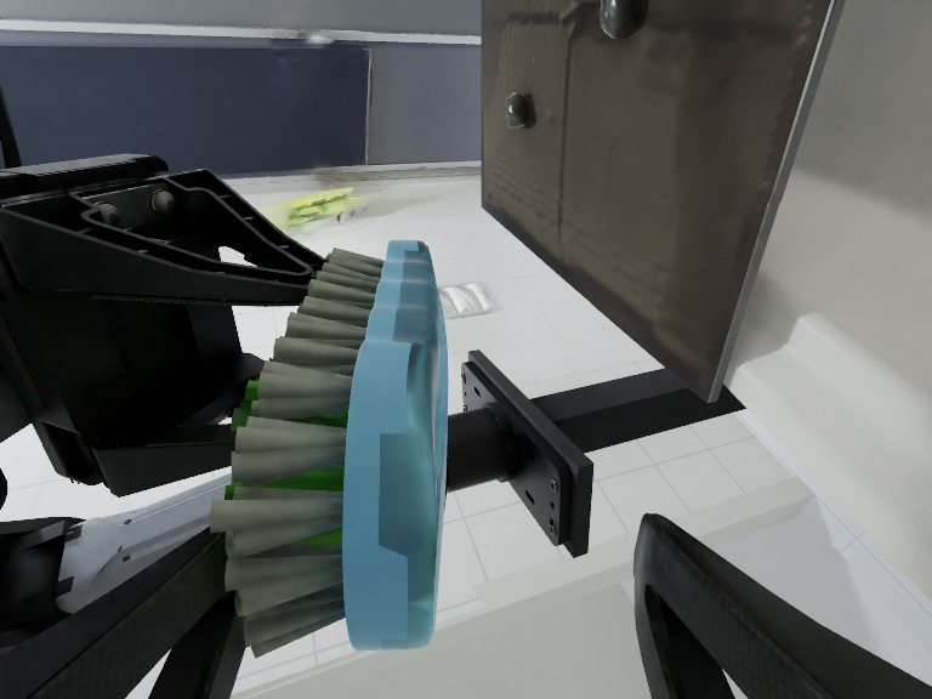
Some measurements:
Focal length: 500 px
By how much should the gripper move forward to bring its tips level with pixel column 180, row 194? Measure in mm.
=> About 98 mm, forward only.
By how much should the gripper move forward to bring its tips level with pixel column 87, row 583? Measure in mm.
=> About 176 mm, forward only.
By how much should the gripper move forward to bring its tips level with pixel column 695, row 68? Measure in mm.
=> About 141 mm, forward only.
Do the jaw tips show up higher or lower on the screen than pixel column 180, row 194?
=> In the image, the jaw tips appear lower than pixel column 180, row 194.
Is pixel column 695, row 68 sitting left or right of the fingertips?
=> I'd say right.
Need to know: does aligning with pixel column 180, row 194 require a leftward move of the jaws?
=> yes
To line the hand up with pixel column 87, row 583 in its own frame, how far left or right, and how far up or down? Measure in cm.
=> Shift 24.4 cm to the left and 21.1 cm down.
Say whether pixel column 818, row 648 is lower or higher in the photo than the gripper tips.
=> Pixel column 818, row 648 is lower in the photo.
